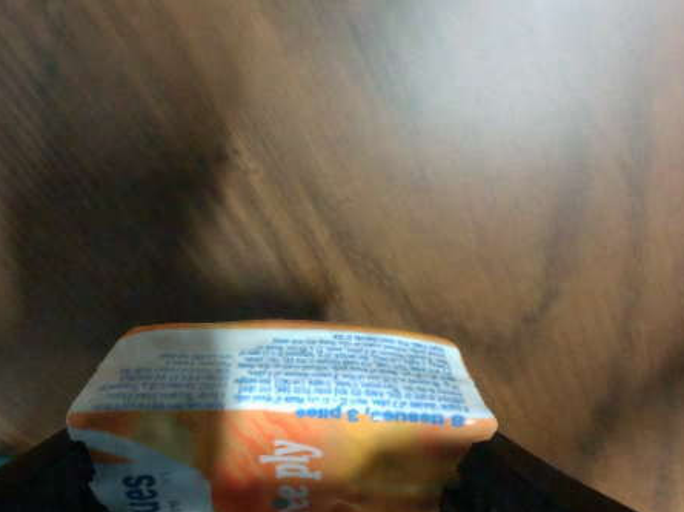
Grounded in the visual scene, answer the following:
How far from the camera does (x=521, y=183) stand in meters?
0.113

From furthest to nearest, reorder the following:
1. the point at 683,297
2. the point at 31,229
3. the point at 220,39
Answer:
the point at 683,297 > the point at 31,229 > the point at 220,39

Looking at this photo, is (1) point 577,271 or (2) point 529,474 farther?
(1) point 577,271

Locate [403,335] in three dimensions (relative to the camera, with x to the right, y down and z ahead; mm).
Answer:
(11, 16, 78)

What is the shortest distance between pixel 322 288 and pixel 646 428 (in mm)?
143

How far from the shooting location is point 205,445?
6.4cm

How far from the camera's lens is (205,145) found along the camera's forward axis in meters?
0.100

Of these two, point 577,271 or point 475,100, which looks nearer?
point 475,100

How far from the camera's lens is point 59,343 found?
132mm

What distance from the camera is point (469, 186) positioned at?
11.2cm

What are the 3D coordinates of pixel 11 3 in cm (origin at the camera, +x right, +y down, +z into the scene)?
(-8.2, -6.3, 8.0)

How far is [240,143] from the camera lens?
101 millimetres

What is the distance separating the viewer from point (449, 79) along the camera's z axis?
98mm

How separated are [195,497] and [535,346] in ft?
0.400

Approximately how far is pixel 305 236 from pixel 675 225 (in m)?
0.106

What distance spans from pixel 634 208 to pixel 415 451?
0.317 ft

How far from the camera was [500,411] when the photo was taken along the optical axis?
159mm

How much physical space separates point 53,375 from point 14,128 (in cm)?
10.4

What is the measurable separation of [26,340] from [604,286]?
0.210 m

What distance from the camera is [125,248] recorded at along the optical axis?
0.374 ft

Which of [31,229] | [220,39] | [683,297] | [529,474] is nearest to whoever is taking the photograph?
[529,474]

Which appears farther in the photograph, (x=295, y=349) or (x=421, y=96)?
(x=421, y=96)

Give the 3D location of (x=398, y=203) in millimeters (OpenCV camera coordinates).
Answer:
(15, -15, 113)
